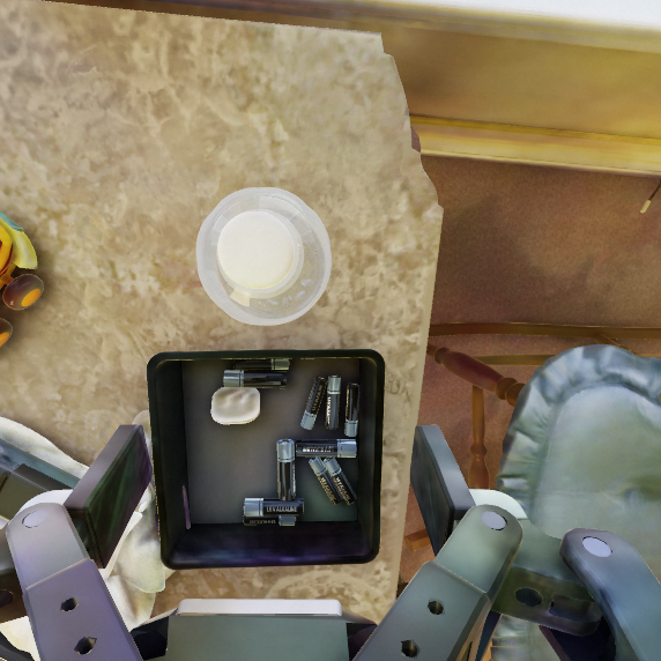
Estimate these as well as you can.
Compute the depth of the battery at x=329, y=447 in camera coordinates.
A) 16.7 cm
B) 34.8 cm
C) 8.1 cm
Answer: B
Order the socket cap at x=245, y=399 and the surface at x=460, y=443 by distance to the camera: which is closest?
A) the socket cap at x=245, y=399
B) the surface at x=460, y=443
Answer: A
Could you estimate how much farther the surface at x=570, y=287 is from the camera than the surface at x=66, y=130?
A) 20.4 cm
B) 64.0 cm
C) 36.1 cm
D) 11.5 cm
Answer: B
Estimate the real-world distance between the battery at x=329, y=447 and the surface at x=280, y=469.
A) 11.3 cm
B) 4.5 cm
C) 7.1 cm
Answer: B
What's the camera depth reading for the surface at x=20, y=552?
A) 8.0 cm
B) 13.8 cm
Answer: A
